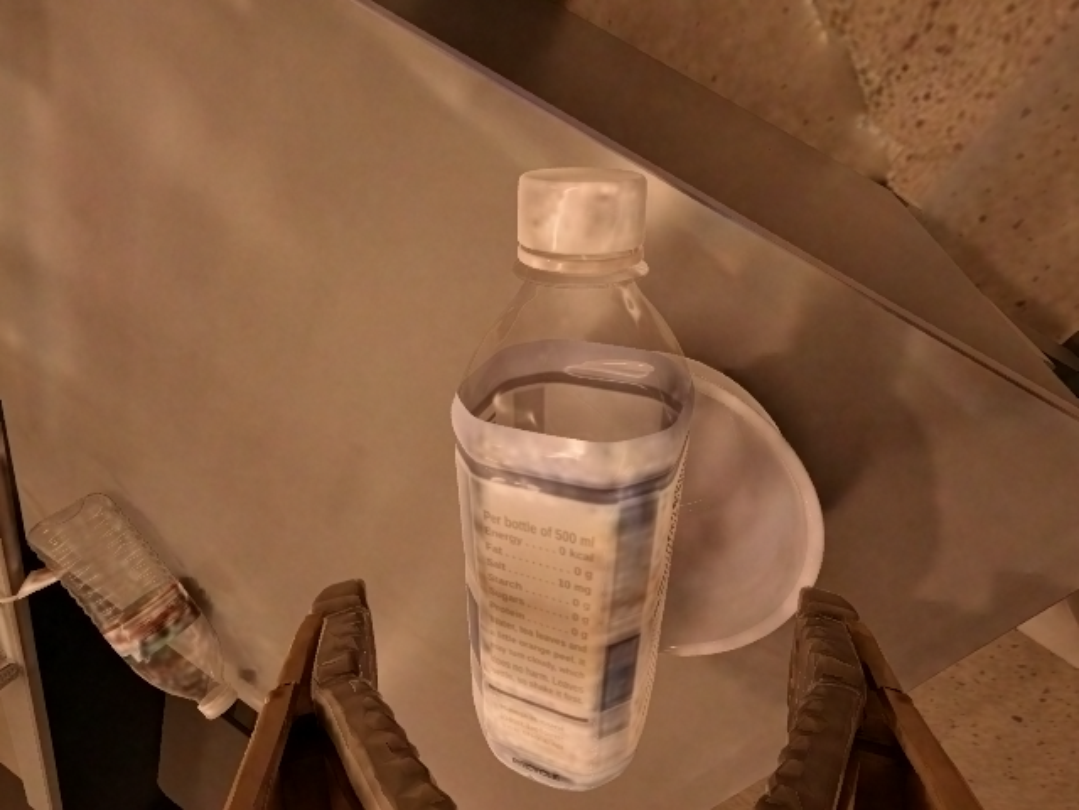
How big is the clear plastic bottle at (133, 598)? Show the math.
True size: about 20.0 cm
Opposite edges: (60, 509), (215, 698)
Size in pixels = sqrt((215 - 60)^2 + (698 - 509)^2) = 244 px
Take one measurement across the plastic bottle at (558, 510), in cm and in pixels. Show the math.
True size: about 5.9 cm
Opposite edges: (458, 496), (675, 528)
Size in pixels = sqrt((675 - 458)^2 + (528 - 496)^2) = 219 px
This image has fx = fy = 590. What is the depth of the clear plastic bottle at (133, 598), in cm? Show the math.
Depth = focal length * true size / size in pixels = 590 * 20.0 / 244 = 48.4 cm
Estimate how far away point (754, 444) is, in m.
0.238
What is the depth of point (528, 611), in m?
0.165
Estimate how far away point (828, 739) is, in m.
0.093
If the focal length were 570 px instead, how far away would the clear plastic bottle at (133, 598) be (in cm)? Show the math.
Depth = focal length * true size / size in pixels = 570 * 20.0 / 244 = 46.7 cm
